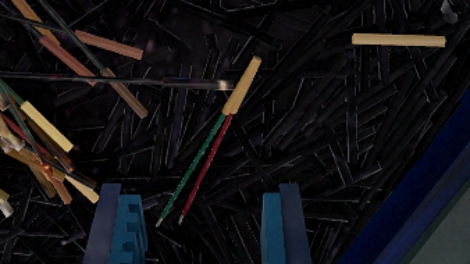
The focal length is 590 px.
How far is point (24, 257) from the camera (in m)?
0.17
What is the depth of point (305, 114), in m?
0.14
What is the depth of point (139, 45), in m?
0.14
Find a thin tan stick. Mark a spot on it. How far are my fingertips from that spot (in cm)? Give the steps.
Where the fingertips would meet: at (201, 214), depth ≈ 11.6 cm
Thin tan stick: at (405, 42), depth ≈ 12.6 cm
Ahead = object depth - fingertip depth = 12.6 - 11.6 = 1.0 cm
Right of the fingertips ≈ 4.3 cm
Down from the fingertips ≈ -3.5 cm
Distance = √(ahead² + right² + down²) = √(1.0² + 4.3² + (-3.5)²) = 5.6 cm
